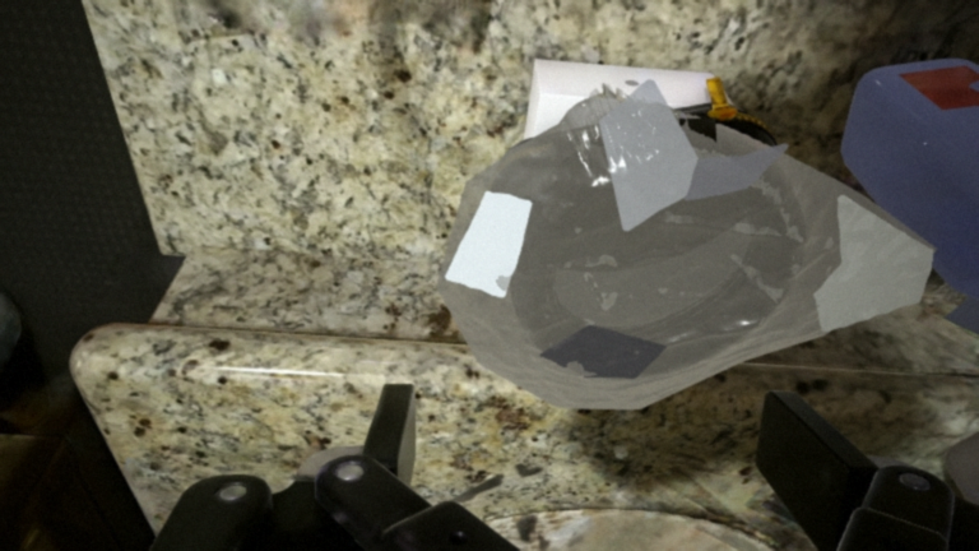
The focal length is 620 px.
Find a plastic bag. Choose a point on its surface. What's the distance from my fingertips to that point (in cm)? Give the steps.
Where the fingertips would meet: pixel (577, 399), depth ≈ 16.8 cm
Plastic bag: pixel (720, 220), depth ≈ 24.6 cm
Ahead = object depth − fingertip depth = 24.6 − 16.8 = 7.8 cm
Right of the fingertips ≈ 6.8 cm
Down from the fingertips ≈ -5.5 cm
Distance = √(ahead² + right² + down²) = √(7.8² + 6.8² + (-5.5)²) = 11.7 cm
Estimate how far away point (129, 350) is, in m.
0.334
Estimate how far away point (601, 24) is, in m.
0.327
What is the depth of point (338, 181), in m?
0.389
